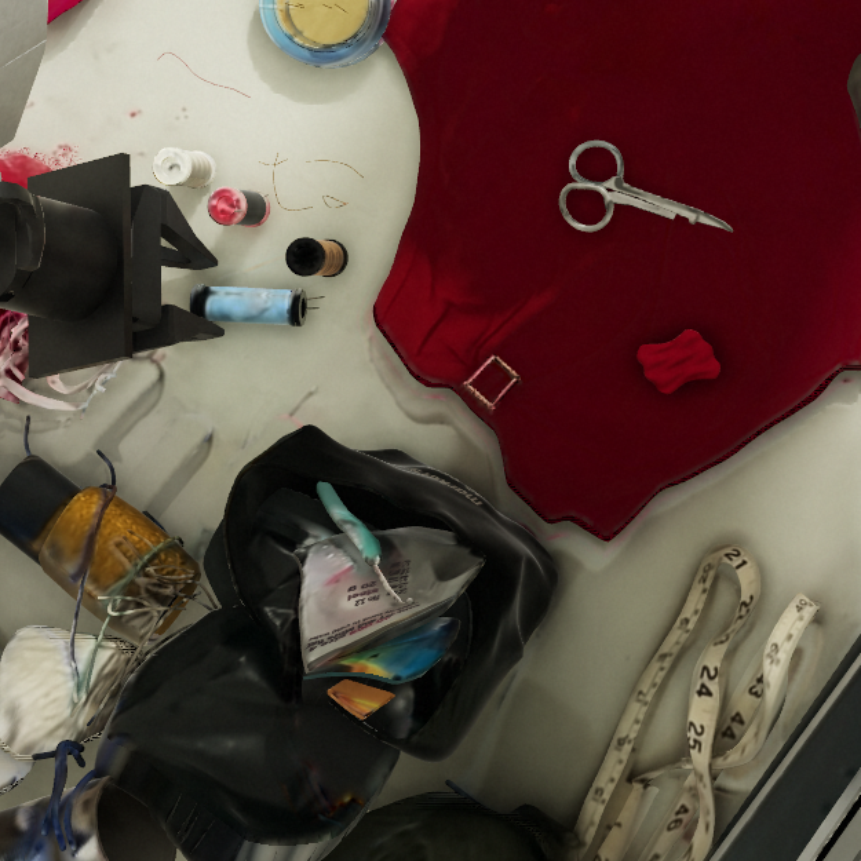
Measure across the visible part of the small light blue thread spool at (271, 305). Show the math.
Actual span ≈ 6.6 cm
Opposite edges: (190, 302), (319, 308)
Apparent span = √((319 - 190)² + (308 - 302)²) = 129 px
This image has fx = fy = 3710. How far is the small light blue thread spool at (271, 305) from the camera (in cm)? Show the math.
Depth = focal length · actual span / apparent span = 3710 · 6.6 / 129 = 189.8 cm
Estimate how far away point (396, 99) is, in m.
1.88
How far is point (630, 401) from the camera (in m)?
1.83
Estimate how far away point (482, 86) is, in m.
1.86
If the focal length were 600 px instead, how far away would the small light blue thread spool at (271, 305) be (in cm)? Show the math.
Depth = focal length · actual span / apparent span = 600 · 6.6 / 129 = 30.7 cm
